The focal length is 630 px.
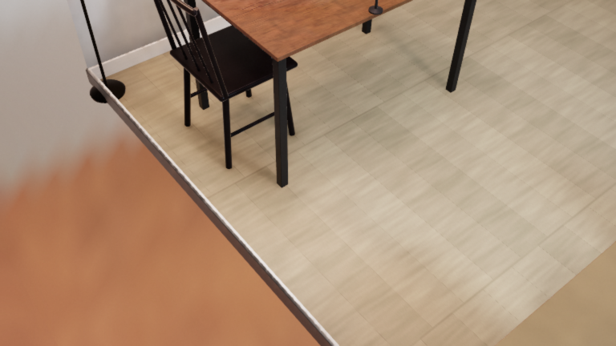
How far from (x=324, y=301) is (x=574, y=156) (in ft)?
4.907

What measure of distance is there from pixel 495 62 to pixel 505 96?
0.982 ft

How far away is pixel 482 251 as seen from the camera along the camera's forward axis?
2.690 meters

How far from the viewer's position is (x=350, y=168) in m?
3.015

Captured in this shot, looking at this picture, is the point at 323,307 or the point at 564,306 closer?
the point at 564,306

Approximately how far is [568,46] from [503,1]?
1.844ft

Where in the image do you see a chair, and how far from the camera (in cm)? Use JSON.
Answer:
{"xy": [234, 63], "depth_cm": 282.3}

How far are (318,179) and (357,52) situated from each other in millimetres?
1032

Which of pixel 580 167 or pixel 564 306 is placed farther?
pixel 580 167

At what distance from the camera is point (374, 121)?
324.9 centimetres

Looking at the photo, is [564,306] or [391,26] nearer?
[564,306]

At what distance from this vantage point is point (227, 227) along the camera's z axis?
2.648 metres

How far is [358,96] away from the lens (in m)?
3.384

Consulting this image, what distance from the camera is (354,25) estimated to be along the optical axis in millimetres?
2540

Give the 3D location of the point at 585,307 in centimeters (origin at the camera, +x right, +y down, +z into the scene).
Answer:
(73.4, 35.6, 166.7)

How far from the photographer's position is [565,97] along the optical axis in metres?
3.401

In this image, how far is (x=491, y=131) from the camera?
126.21 inches

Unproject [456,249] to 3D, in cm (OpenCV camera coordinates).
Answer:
(63.7, 32.8, 269.4)
